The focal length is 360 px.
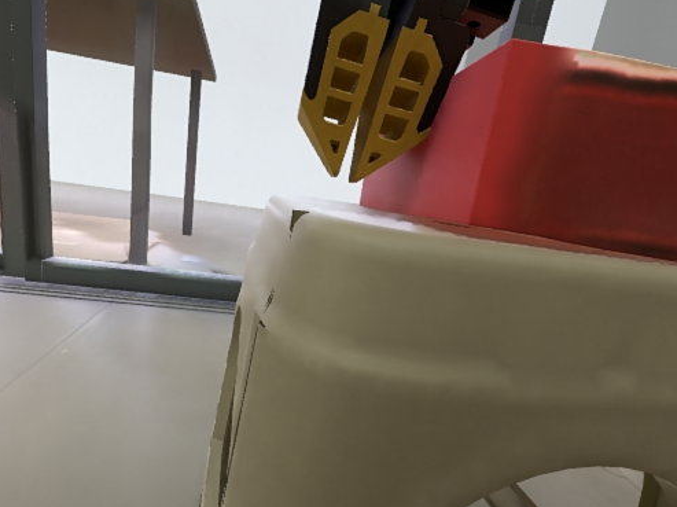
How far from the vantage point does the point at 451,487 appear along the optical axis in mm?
108

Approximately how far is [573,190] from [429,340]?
7.3 centimetres

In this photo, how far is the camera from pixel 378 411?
0.335 feet

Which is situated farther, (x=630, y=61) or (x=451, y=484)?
(x=630, y=61)

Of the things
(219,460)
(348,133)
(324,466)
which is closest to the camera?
(324,466)

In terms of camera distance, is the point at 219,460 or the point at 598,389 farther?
the point at 219,460

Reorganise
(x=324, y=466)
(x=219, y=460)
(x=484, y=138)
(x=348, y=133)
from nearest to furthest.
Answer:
(x=324, y=466)
(x=484, y=138)
(x=348, y=133)
(x=219, y=460)

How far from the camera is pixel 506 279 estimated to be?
0.362 feet

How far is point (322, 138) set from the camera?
16.4 centimetres

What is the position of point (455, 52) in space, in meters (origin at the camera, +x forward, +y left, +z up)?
(0.153, -0.044, 0.077)

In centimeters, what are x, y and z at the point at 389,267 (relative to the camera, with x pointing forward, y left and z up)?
(10.6, -1.4, -0.4)

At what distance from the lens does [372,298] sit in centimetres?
10.5

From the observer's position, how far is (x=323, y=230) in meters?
0.116

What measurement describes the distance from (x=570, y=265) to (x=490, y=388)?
0.146 ft

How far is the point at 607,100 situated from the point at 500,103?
0.035 metres

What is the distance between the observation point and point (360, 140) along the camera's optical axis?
0.590 ft

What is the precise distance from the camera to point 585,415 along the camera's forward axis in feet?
0.387

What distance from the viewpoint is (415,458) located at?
0.105m

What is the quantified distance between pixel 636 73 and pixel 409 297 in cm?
10.4

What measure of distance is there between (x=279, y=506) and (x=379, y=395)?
0.050 metres

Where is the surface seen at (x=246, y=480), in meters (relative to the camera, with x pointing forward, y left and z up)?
(0.119, 0.032, -0.079)

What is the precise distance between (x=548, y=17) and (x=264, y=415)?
1044 millimetres

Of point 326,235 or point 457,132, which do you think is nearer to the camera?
point 326,235
